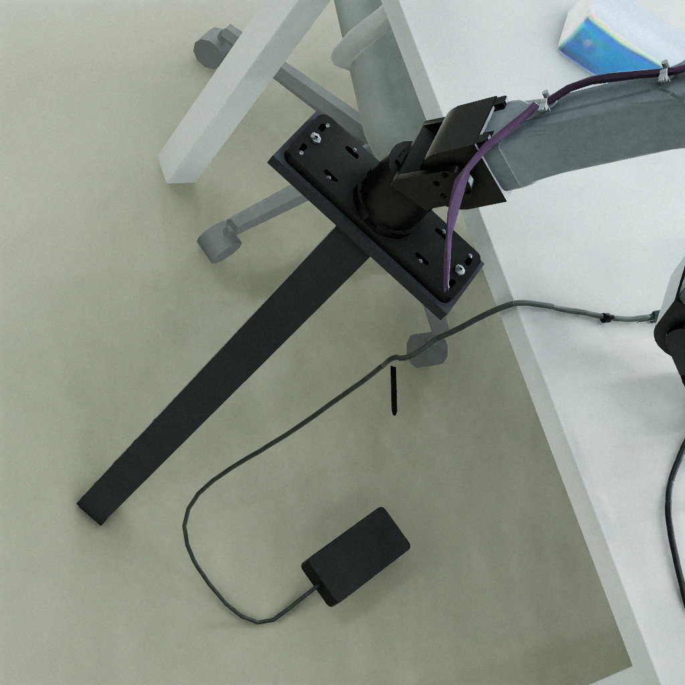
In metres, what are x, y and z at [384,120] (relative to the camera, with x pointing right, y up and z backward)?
(0.053, 0.282, -1.857)

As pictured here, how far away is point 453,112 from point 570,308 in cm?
24.6

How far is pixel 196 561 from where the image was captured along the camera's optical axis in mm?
1858

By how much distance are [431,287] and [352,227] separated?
0.09 m

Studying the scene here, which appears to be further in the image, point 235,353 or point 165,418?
point 165,418

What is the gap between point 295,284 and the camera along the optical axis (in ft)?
4.63

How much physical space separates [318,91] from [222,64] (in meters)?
0.28

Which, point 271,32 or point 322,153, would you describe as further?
point 271,32

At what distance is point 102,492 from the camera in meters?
1.83

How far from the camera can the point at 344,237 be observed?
133.7cm

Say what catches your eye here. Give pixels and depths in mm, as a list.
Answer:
- black cable (674, 554): 1297 mm

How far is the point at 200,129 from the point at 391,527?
24.83 inches

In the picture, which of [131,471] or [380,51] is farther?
[380,51]

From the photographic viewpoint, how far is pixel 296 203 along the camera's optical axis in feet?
7.13

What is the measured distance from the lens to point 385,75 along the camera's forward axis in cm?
188.3

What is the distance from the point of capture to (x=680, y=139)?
1115 mm

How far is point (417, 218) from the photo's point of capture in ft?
4.21

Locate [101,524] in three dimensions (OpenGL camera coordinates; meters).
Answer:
(-0.311, -0.234, -1.882)
